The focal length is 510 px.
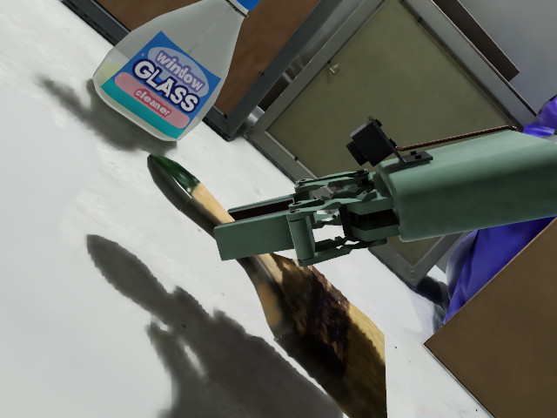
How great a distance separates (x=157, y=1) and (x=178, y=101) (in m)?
0.199

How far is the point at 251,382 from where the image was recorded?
362 millimetres

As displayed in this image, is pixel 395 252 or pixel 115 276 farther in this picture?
pixel 395 252

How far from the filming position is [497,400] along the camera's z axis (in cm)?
65.9

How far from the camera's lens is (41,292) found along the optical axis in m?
0.285

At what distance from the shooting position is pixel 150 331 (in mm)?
325

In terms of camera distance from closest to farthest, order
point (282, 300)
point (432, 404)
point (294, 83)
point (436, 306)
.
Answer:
point (282, 300) → point (432, 404) → point (294, 83) → point (436, 306)

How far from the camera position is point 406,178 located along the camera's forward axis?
0.297 meters

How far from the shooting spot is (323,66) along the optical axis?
709mm

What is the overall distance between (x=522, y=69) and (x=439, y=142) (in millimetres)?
610

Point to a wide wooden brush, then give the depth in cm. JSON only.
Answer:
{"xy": [319, 344], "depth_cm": 31.8}

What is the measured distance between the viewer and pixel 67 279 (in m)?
0.305

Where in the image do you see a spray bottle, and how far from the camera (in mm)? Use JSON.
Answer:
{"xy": [164, 86], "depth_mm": 476}

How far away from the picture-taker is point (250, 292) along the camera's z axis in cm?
44.4

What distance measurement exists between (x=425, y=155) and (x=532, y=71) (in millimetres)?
646

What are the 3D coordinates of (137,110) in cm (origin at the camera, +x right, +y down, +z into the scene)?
(-13.6, -9.5, 48.9)

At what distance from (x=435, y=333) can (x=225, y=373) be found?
39.5 centimetres

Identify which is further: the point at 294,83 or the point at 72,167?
the point at 294,83

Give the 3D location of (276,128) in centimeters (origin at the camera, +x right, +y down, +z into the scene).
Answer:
(-0.3, -11.4, 72.1)
